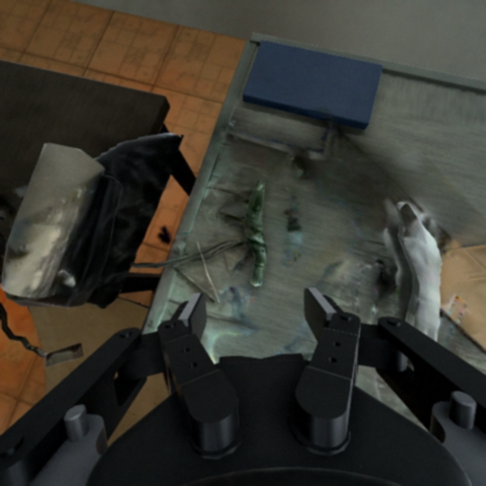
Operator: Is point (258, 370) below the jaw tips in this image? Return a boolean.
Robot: true
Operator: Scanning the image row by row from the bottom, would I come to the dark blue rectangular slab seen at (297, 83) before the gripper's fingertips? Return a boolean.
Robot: false
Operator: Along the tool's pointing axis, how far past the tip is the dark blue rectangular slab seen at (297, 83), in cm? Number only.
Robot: 21
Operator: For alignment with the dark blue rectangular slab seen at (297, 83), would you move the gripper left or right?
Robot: right
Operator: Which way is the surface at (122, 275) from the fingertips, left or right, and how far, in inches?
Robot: 8 left
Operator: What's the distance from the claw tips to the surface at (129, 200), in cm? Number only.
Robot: 27
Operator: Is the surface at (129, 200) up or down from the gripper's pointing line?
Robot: up
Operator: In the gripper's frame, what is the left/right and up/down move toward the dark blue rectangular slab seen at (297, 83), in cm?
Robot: 7 right and 23 up
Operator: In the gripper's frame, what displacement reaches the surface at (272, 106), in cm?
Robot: 3 right, 20 up and 21 forward
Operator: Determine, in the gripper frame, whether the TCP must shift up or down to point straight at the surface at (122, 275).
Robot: down
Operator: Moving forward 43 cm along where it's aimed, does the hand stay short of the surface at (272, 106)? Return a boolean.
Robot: false
